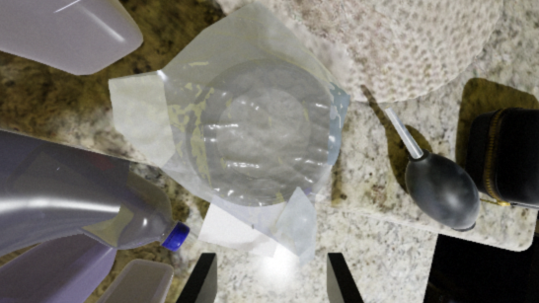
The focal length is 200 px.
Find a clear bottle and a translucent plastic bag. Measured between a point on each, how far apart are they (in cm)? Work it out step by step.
Clear bottle: at (148, 224), depth ≈ 22.3 cm
Translucent plastic bag: at (228, 122), depth ≈ 15.4 cm
Difference in the image plane ≈ 15.4 cm
Depth difference = 22.3 - 15.4 = 6.9 cm
Total distance = √(difference in the image plane² + depth difference²) = √(15.4² + 6.9²) = 16.9 cm
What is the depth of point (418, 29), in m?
0.221
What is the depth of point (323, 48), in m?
0.198
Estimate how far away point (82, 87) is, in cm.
16.2
